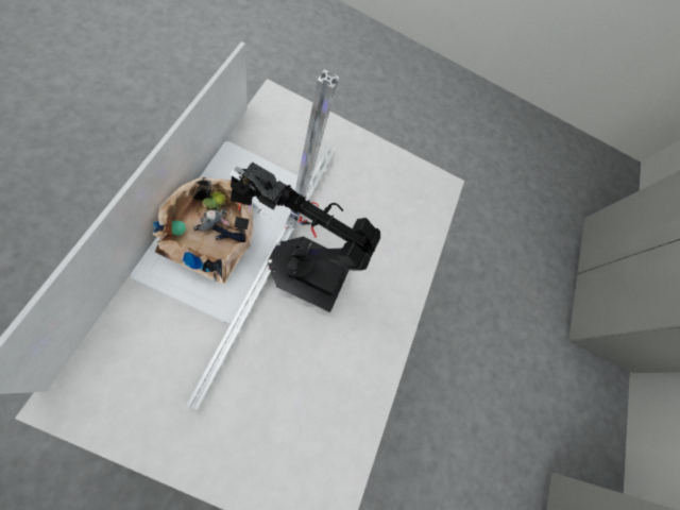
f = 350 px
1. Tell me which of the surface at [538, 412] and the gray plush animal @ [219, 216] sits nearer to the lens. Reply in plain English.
Closer: the gray plush animal @ [219, 216]
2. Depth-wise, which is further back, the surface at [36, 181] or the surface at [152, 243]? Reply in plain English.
The farther one is the surface at [36, 181].
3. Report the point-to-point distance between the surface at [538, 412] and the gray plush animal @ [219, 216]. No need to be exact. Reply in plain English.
Roughly 6 feet.
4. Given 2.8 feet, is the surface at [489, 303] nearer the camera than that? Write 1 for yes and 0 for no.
0
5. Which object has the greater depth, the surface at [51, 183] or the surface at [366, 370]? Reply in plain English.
the surface at [51, 183]
